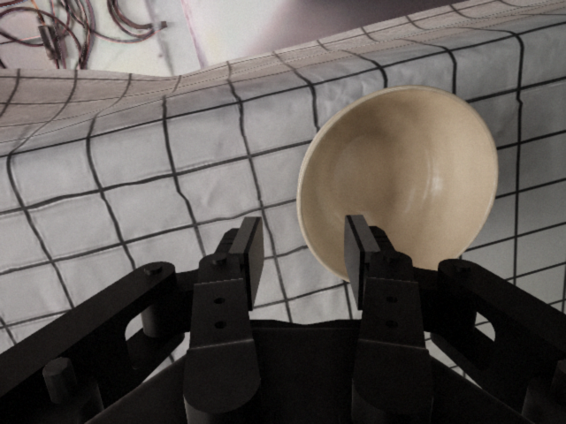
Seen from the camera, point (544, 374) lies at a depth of 7.8 centimetres.
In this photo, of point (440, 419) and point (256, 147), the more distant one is point (256, 147).
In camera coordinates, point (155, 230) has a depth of 25.0 centimetres.
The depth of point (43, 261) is 24.5 centimetres.
